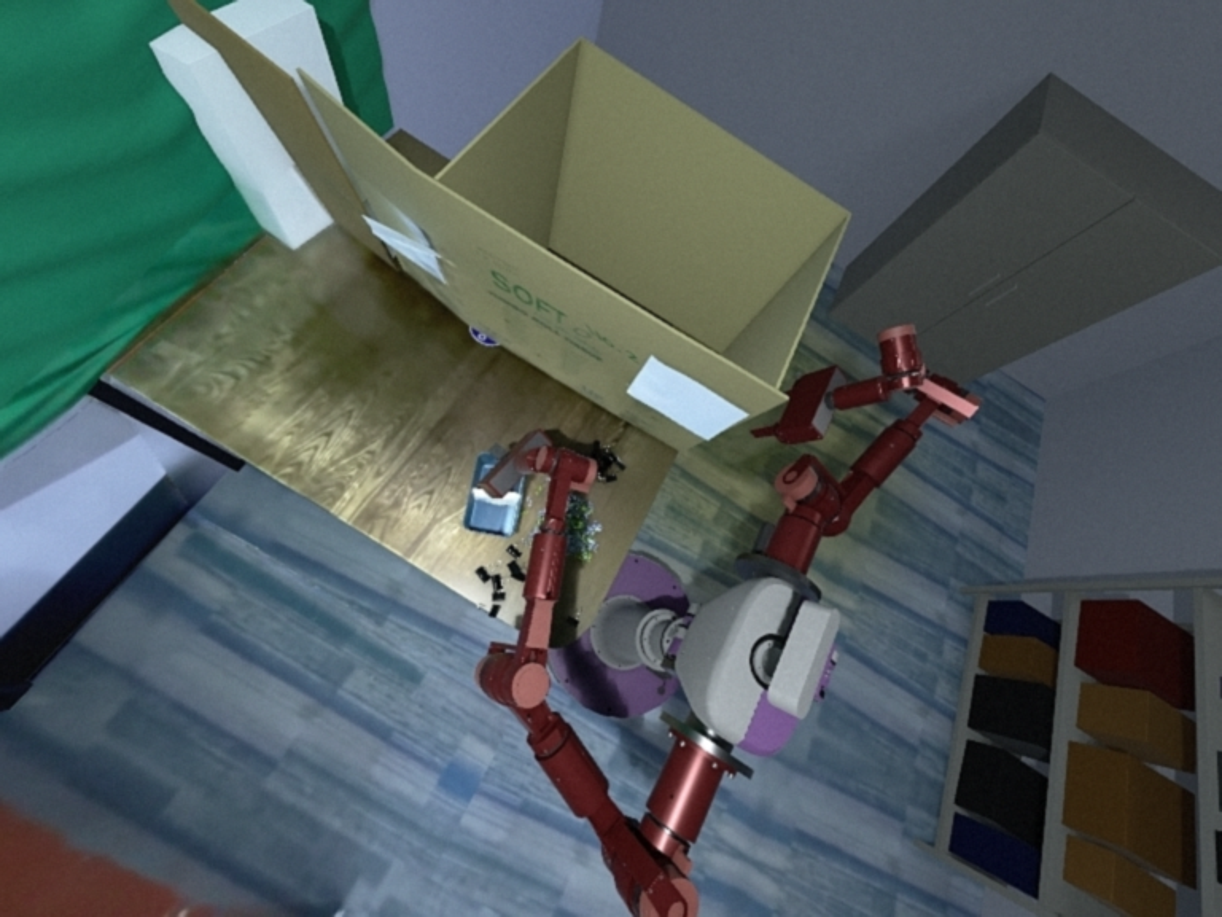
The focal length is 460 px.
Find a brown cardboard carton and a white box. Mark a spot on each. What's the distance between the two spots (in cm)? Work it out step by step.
Brown cardboard carton: pixel (522, 180), depth ≈ 109.2 cm
White box: pixel (269, 187), depth ≈ 115.4 cm
Gap in the image plane ≈ 65.2 cm
Depth gap = 115.4 − 109.2 = 6.2 cm
Straight-line distance = √(gap in the image plane² + depth gap²) = √(65.2² + 6.2²) = 65.5 cm
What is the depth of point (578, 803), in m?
0.736
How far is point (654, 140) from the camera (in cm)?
109.0
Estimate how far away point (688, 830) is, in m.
0.721
